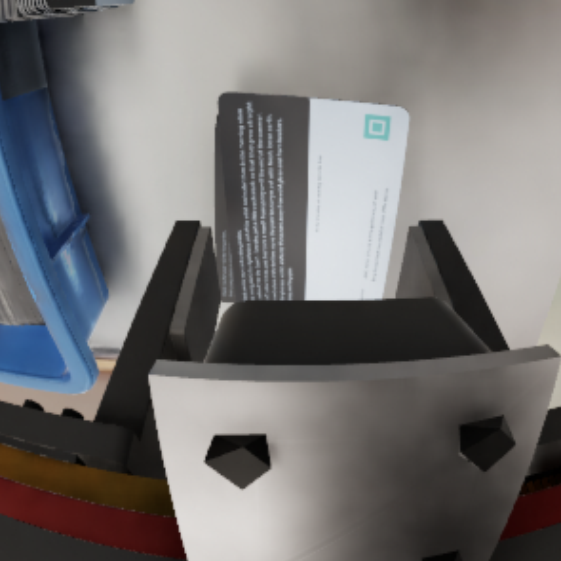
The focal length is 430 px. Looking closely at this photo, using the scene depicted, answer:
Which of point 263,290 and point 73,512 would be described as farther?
point 263,290

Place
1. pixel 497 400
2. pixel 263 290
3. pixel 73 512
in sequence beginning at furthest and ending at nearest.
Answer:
pixel 263 290, pixel 73 512, pixel 497 400

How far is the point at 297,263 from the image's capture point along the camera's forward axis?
145mm

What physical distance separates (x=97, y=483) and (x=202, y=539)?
0.107 feet

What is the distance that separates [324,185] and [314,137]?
1.5 cm

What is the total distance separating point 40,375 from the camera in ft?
0.641

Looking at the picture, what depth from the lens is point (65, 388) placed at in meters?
0.196

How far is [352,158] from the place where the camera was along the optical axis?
4.48 inches

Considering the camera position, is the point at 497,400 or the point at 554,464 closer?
the point at 497,400

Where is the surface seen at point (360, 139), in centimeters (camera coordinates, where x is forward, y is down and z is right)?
(10.9, -3.8, 2.2)

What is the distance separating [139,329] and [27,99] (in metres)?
0.139

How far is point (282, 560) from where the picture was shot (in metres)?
0.031

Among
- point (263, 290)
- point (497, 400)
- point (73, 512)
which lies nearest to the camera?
point (497, 400)

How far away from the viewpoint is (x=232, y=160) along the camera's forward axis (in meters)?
0.124

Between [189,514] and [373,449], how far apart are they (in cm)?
1.5

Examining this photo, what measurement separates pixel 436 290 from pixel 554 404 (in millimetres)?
1880

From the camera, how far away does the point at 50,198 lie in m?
0.176

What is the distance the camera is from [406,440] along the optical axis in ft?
0.088

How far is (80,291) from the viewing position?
20.1cm

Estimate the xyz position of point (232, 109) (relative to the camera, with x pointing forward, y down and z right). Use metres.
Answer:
(0.113, -0.048, -0.014)

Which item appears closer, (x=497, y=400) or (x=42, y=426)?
(x=497, y=400)

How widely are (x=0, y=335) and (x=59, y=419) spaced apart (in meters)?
0.208

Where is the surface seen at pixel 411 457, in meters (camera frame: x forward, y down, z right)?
(0.027, 0.013, 0.009)
